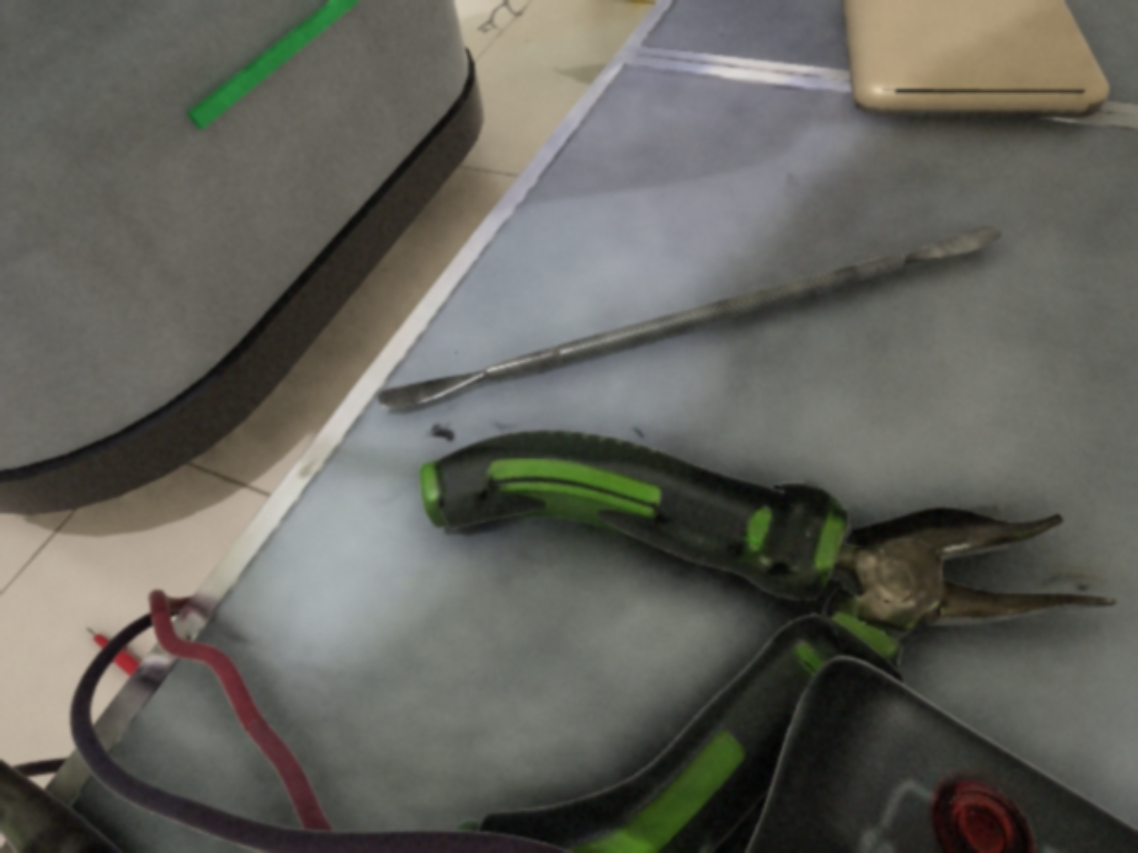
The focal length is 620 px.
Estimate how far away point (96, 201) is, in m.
0.304
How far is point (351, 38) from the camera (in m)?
0.417
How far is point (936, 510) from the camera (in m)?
0.113
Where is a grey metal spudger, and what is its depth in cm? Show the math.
Pixel: (873, 265)
Edges: (378, 402), (1000, 232)
Size in pixels = √((1000 − 378)² + (402 − 232)²) = 645 px
Physical size ≈ 16.3 cm
Distance from the camera = focal length × physical size ÷ size in pixels = 620 × 16.3 ÷ 645 = 15.7 cm
